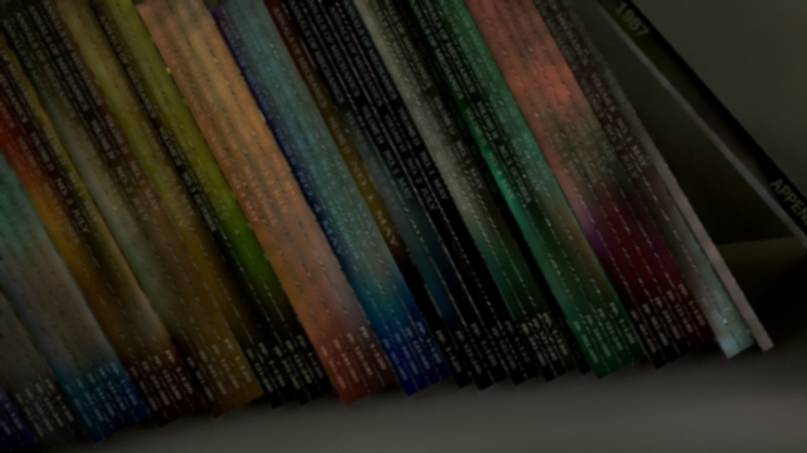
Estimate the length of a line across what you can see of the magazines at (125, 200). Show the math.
Real size ≈ 2.8 cm
Opposite edges: (102, 213), (153, 185)
Size in pixels = √((153 − 102)² + (213 − 185)²) = 58 px
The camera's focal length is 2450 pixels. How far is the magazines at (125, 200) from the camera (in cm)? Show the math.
Depth = focal length × real size ÷ size in pixels = 2450 × 2.8 ÷ 58 = 118.3 cm
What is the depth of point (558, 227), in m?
1.214
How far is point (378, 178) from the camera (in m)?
1.193
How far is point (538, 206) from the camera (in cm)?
120.8
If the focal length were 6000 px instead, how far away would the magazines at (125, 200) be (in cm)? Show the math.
Depth = focal length × real size ÷ size in pixels = 6000 × 2.8 ÷ 58 = 289.7 cm
